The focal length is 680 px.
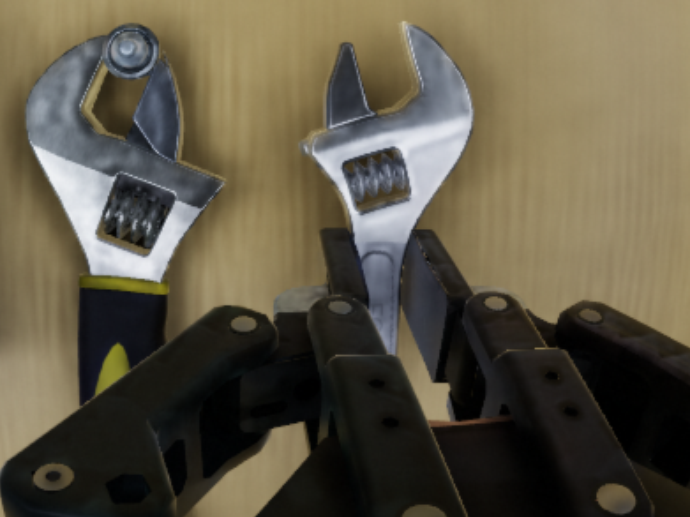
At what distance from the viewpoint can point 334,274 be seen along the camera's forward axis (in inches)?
5.69

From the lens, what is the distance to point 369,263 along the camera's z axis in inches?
6.69

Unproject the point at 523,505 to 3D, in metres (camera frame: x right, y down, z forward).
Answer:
(0.025, 0.033, 0.087)

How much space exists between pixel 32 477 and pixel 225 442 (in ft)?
0.154

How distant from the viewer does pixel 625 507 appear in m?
0.077

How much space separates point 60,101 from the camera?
16.1 cm

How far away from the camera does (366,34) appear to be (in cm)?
18.4

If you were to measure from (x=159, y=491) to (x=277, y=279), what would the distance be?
11.6 cm

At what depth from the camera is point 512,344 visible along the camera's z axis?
0.386ft

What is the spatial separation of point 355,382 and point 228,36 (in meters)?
0.116

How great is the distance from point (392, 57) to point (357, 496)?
5.34 inches

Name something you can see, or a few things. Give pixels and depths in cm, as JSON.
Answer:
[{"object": "silver adjustable wrench", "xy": [380, 226], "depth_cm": 16.7}, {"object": "black handled wrench", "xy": [94, 156], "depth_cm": 16.4}]

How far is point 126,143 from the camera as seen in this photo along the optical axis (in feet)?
0.544

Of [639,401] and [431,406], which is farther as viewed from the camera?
[431,406]

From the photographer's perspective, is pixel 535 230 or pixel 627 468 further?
pixel 535 230

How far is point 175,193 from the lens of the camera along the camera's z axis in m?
0.170

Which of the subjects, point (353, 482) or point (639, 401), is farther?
point (639, 401)

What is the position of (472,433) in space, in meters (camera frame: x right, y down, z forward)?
(0.020, 0.027, 0.102)
